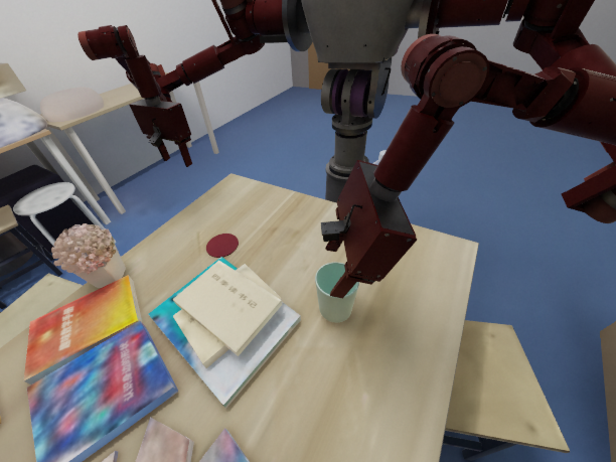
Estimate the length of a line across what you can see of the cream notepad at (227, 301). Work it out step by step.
Physical span ~ 12.6 cm
Endpoints: (205, 328), (247, 278)
Span in pixels = sqrt((247 - 205)**2 + (328 - 278)**2) = 65 px
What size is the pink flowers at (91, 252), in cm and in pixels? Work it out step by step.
Physical span ~ 16.5 cm
Endpoints: (59, 235), (124, 270)
Span in pixels = sqrt((124 - 59)**2 + (270 - 235)**2) = 74 px
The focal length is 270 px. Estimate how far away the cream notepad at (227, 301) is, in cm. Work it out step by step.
Depth = focal length * physical span / span in pixels = 270 * 12.6 / 65 = 52.3 cm
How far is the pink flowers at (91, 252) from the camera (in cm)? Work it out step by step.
Depth = focal length * physical span / span in pixels = 270 * 16.5 / 74 = 60.2 cm
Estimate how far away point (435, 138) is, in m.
0.274
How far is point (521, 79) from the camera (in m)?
0.272
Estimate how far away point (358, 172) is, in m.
0.389
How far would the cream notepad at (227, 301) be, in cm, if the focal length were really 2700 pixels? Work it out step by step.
Depth = focal length * physical span / span in pixels = 2700 * 12.6 / 65 = 523.4 cm
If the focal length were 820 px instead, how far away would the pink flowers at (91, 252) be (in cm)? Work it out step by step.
Depth = focal length * physical span / span in pixels = 820 * 16.5 / 74 = 182.8 cm
